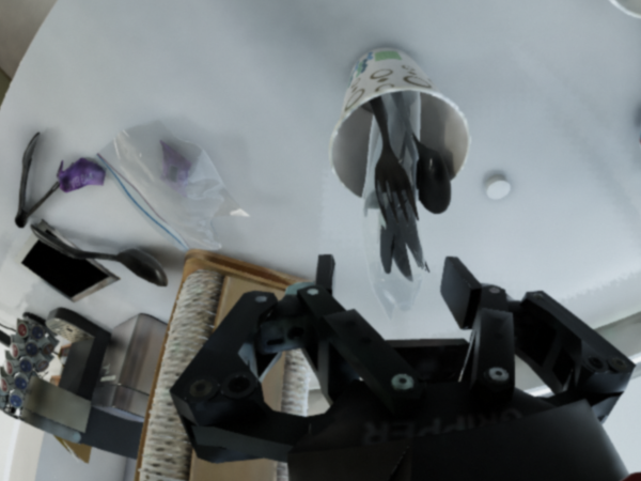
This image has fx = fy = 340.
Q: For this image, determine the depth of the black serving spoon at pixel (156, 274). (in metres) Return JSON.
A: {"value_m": 0.50}
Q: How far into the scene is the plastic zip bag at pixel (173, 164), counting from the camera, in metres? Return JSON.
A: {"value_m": 0.31}
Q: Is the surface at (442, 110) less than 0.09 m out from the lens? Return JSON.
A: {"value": false}
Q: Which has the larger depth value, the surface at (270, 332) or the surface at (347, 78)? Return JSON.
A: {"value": "surface at (347, 78)"}
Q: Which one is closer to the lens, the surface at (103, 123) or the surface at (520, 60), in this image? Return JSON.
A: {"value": "surface at (520, 60)"}
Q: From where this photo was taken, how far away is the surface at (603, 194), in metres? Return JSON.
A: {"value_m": 0.33}
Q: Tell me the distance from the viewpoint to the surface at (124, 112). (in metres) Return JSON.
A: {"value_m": 0.30}
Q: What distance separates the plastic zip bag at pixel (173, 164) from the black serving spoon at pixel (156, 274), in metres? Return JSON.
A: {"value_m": 0.25}
